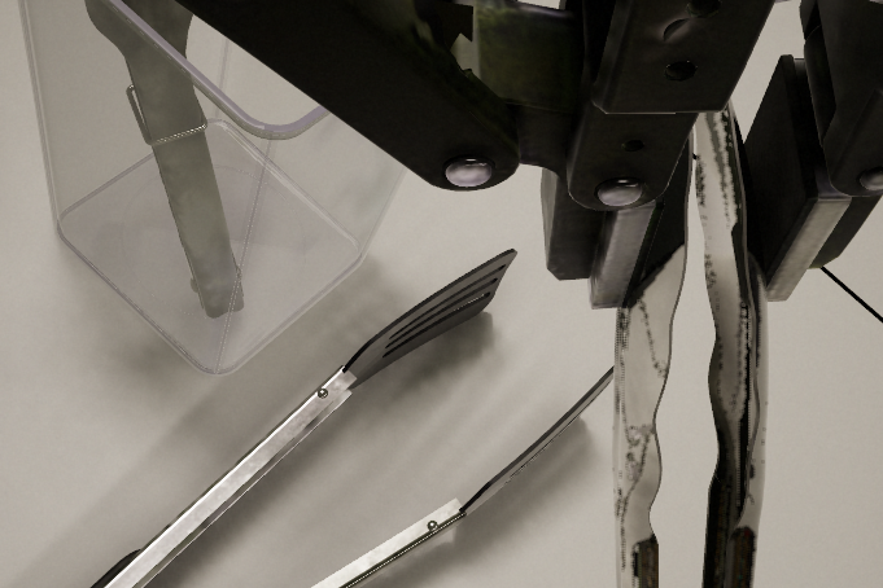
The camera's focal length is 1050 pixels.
(1) Teleop check — nudging the hand 4 centimetres forward, would it still be short of the surface at (620, 527)? True or false?
Solution: False.
(2) Vertical misalignment, gripper frame, to the surface at (620, 527): how much and which way? A rough figure will do. Write numbers in words.
Solution: Four centimetres down.
